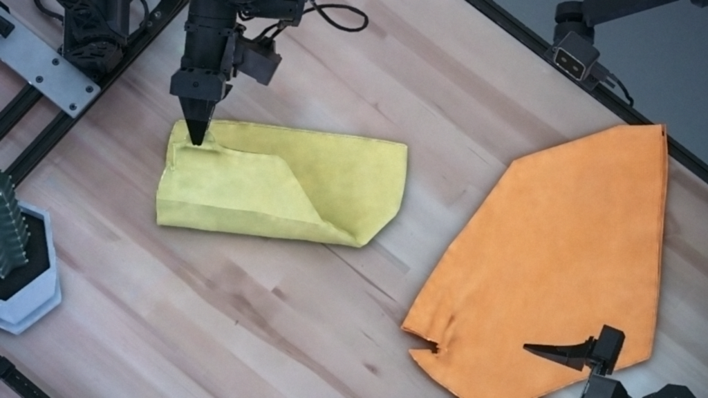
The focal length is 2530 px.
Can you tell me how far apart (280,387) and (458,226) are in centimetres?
29.3

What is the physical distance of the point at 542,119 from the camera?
310.6 cm

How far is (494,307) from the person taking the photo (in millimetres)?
3016

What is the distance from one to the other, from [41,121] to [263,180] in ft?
1.023

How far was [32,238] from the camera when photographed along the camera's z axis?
2.909 meters

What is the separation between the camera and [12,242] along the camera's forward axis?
2832 millimetres

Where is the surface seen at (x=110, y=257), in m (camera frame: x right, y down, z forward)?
(-0.291, 0.070, 3.035)

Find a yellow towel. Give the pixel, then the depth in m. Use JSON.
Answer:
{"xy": [248, 161], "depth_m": 2.953}

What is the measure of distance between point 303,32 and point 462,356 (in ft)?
1.509

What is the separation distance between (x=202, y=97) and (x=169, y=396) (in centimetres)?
37.2

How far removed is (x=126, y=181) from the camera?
10.060 feet

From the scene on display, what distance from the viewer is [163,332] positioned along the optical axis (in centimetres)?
300.6

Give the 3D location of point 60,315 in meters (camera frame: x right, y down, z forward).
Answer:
(-0.349, 0.139, 3.010)

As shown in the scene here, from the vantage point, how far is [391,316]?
302.0 cm

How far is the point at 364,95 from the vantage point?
3.111 m
